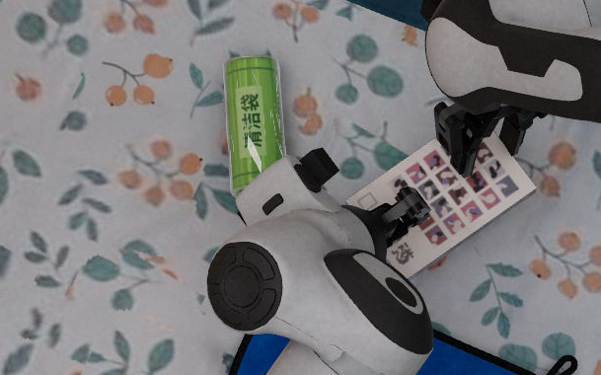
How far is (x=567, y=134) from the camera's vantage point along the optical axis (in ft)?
6.605

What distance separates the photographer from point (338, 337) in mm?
1578

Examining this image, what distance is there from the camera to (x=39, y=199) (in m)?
2.027

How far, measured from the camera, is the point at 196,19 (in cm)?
206.3

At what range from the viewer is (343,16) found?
205.5 centimetres

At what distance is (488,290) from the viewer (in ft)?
6.502

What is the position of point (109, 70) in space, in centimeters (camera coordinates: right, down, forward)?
(-19.1, -11.7, 205.5)

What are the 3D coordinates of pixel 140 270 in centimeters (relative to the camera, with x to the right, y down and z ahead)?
(-15.6, 8.1, 200.5)

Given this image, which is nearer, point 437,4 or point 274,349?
point 437,4

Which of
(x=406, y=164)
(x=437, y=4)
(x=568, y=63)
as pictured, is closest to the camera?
(x=568, y=63)

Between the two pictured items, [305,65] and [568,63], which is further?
[305,65]

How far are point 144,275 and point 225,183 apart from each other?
121 mm

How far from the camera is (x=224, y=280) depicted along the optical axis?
1.586 meters

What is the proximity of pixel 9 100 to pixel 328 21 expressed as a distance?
328 millimetres

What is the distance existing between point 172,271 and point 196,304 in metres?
0.041

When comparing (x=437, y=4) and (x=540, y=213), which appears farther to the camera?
(x=540, y=213)

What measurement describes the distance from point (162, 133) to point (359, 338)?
0.523 metres

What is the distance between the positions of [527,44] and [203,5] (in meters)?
0.623

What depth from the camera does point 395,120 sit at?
2027 millimetres

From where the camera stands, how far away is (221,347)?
198.4 cm

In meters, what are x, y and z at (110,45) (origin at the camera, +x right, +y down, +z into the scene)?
(-0.191, -0.142, 2.061)

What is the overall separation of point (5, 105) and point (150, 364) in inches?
11.92

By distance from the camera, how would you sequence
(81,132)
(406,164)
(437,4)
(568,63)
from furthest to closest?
(81,132) → (406,164) → (437,4) → (568,63)
